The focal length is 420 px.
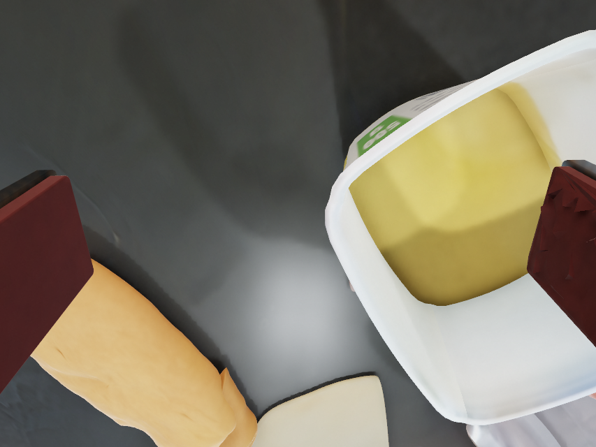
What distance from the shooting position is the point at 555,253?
74 mm

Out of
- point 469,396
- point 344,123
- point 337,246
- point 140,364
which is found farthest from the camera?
point 140,364

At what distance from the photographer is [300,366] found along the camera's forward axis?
0.252 metres

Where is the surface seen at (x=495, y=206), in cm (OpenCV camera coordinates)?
(8.4, -0.7, 18.4)

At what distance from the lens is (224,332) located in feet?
0.789

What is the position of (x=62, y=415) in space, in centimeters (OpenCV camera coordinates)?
(-15.6, 12.7, 27.0)

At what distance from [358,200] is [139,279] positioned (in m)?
0.126

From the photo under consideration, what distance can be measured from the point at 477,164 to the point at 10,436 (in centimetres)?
33.7

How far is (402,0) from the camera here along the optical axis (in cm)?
16.7

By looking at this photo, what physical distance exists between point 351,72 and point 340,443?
231mm

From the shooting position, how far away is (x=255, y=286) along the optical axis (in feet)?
0.742

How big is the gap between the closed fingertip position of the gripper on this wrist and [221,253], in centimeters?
14.5

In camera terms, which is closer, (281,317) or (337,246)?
(337,246)

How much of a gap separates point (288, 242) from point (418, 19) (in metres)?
0.114

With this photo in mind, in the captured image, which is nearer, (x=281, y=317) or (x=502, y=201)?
(x=502, y=201)

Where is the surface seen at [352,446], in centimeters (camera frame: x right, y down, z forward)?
(3.6, 14.7, 27.9)

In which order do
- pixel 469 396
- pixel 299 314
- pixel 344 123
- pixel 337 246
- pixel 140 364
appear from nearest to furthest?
pixel 337 246 < pixel 469 396 < pixel 344 123 < pixel 140 364 < pixel 299 314

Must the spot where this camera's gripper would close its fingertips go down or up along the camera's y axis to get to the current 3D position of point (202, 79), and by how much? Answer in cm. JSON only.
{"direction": "up", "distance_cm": 6.2}

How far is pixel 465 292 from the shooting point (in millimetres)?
204

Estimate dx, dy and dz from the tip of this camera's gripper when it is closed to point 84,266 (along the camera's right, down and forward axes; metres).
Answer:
(-0.042, 0.008, 0.000)

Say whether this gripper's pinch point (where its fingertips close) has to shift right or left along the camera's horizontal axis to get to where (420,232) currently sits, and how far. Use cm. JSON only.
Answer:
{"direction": "right", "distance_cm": 5.3}

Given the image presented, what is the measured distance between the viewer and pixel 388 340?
5.50 inches

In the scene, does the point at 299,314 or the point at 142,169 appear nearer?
the point at 142,169

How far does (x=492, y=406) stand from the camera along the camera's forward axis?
0.527 ft

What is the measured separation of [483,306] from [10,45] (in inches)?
9.33

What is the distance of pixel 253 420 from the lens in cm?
26.1

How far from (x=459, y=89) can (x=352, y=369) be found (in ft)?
0.582
